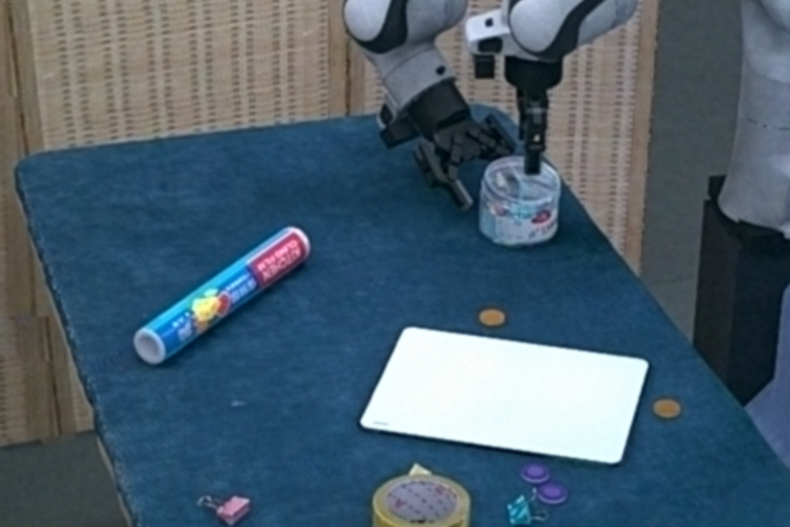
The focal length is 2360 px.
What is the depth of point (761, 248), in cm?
306.2
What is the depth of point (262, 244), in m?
2.944
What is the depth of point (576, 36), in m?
2.786
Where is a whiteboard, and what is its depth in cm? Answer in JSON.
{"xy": [512, 398], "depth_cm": 272.0}
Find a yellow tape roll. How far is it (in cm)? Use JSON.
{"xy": [390, 501], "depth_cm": 247.0}
